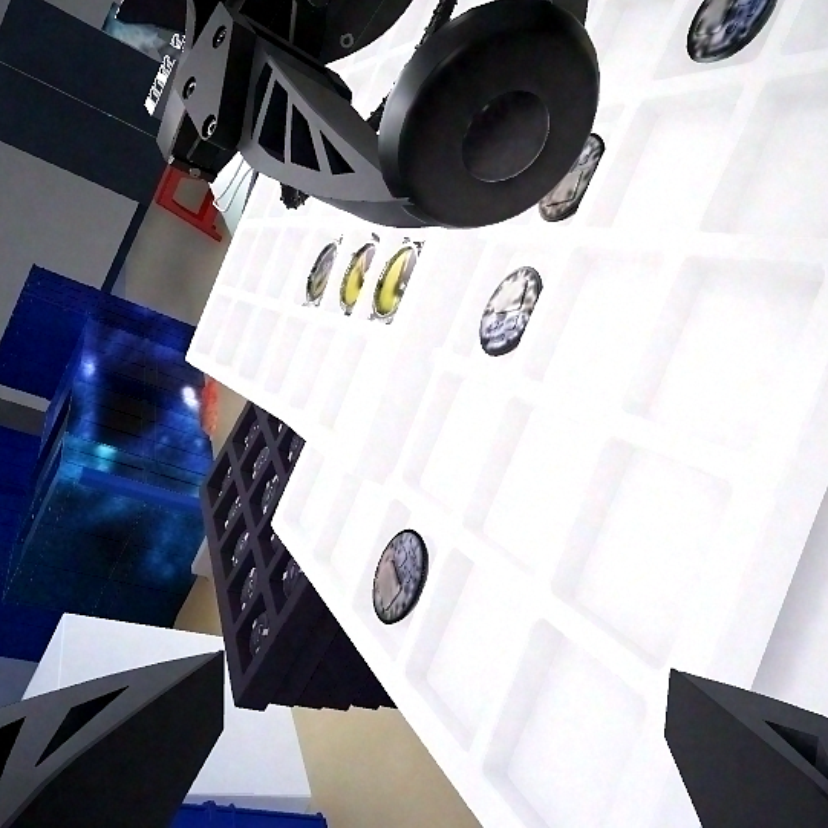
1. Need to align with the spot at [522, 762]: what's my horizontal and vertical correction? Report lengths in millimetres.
right: 29, down: 131
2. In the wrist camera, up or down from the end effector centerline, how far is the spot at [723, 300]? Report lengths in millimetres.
up: 49
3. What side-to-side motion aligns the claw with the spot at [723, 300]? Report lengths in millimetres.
right: 106
